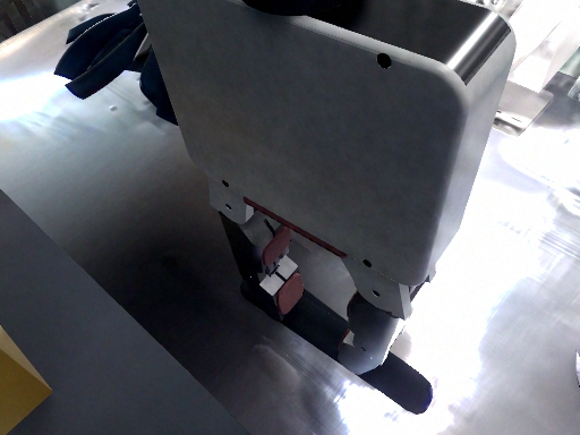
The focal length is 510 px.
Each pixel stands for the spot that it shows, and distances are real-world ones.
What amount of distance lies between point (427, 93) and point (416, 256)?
86mm

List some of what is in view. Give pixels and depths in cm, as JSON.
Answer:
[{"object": "dark fabric strip", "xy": [393, 370], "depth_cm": 41.2}]

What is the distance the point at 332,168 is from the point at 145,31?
1.982 ft

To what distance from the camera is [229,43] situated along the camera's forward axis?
0.665ft

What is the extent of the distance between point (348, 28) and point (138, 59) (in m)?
0.599

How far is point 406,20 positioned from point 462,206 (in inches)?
3.74

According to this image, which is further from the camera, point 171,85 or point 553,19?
point 553,19

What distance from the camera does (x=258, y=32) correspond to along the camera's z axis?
0.614 feet

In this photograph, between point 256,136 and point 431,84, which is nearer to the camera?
point 431,84

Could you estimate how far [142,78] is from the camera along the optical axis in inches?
24.27

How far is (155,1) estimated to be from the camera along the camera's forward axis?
214 mm

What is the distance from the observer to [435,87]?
0.154m

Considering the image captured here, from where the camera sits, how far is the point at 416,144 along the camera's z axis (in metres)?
0.176

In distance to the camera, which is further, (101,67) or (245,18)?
(101,67)

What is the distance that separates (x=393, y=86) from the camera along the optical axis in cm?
16.4

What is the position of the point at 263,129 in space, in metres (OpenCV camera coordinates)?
(-0.012, -0.040, 0.230)

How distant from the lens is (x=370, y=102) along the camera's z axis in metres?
0.176

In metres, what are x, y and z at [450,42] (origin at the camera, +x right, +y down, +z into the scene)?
(0.049, -0.054, 0.156)
